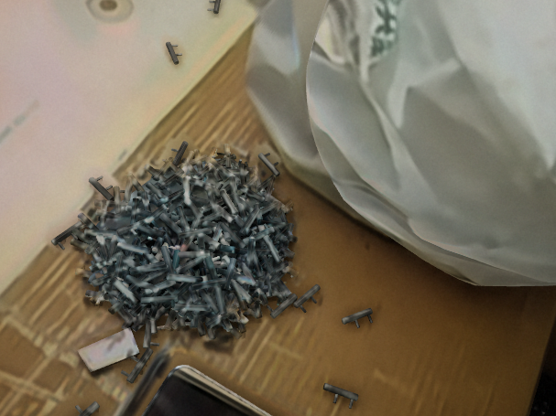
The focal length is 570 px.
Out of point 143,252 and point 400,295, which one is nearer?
point 143,252

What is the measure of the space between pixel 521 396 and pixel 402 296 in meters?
0.099

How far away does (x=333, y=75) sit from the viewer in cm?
34.7

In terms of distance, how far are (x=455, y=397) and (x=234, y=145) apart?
232 millimetres

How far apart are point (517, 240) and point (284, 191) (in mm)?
181

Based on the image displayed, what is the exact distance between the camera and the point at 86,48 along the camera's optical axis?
1.479 ft

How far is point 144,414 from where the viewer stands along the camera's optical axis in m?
0.318

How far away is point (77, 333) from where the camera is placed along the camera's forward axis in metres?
0.345

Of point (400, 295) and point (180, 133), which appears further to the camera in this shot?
point (180, 133)

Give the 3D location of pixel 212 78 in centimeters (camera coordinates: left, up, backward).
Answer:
(5.2, 10.4, -45.9)

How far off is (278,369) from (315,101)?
17.5 cm

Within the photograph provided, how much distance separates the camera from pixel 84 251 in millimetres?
370

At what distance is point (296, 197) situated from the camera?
1.372 ft

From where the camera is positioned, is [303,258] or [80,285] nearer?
[80,285]

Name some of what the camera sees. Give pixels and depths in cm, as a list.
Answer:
- small whitish rectangle (116, 351): 33.9 cm

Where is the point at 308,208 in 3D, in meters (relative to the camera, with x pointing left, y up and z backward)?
(-0.022, 0.000, -0.415)

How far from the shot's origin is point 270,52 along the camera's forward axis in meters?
0.483

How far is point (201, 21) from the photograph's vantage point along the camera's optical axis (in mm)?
486
